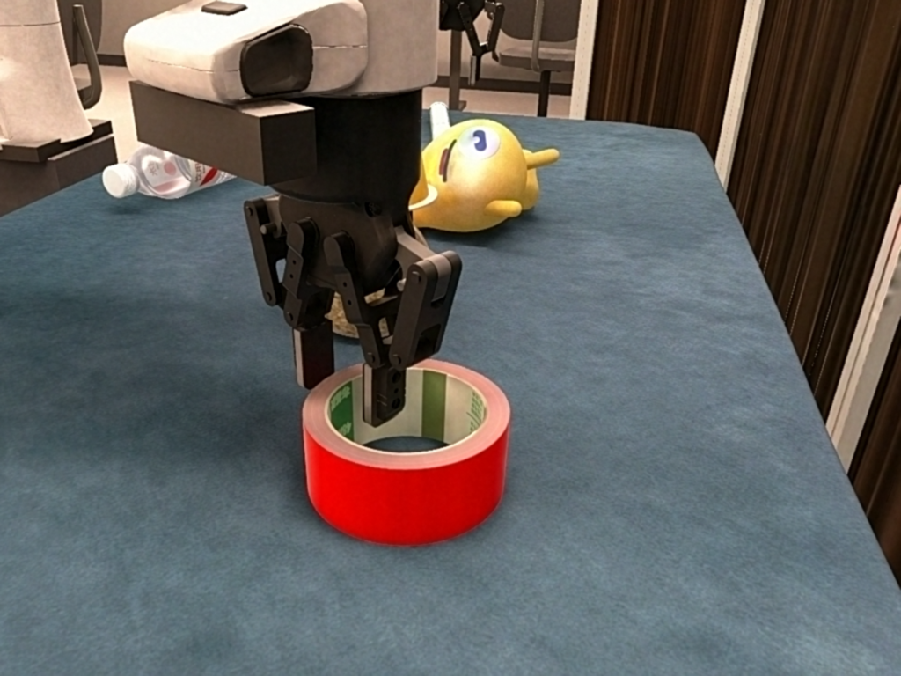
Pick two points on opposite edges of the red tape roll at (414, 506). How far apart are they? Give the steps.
True size: about 9.9 cm
Opposite edges: (305, 458), (506, 447)
Apparent size = sqrt((506 - 305)^2 + (458 - 447)^2) = 201 px
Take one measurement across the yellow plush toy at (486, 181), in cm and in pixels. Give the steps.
True size: about 10.2 cm
Opposite edges: (478, 230), (496, 122)
Apparent size = sqrt((496 - 478)^2 + (230 - 122)^2) = 109 px
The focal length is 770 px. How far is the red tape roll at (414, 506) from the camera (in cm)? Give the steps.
Depth = focal length * true size / apparent size = 770 * 9.9 / 201 = 37.9 cm
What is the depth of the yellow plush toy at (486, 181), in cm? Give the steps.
Depth = focal length * true size / apparent size = 770 * 10.2 / 109 = 72.1 cm
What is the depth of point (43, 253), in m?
0.679
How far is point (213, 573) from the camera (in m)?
0.347
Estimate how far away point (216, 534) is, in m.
0.369
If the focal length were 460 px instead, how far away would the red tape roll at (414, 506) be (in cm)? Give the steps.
Depth = focal length * true size / apparent size = 460 * 9.9 / 201 = 22.7 cm
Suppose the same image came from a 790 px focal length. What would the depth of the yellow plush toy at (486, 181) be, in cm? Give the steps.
Depth = focal length * true size / apparent size = 790 * 10.2 / 109 = 73.9 cm
